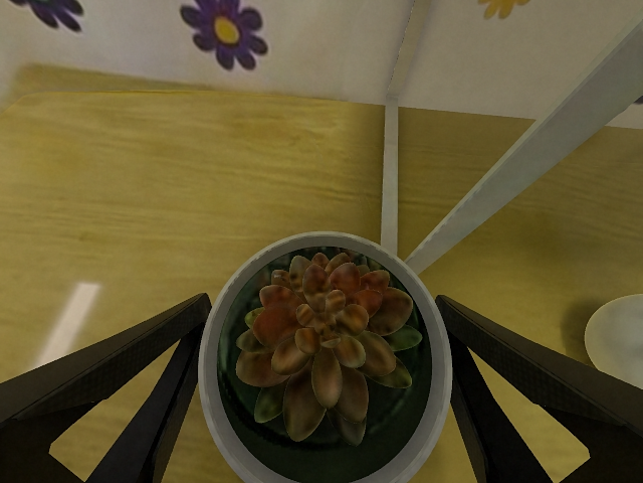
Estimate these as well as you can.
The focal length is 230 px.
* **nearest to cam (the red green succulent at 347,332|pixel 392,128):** The red green succulent at 347,332.
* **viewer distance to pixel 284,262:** 11.4 centimeters.
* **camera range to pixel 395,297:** 8.8 centimeters.
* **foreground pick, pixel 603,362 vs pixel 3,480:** Pixel 3,480.
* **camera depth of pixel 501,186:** 6.5 centimeters.
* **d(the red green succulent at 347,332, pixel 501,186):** 6.4 centimeters.
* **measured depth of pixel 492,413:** 7.4 centimeters.
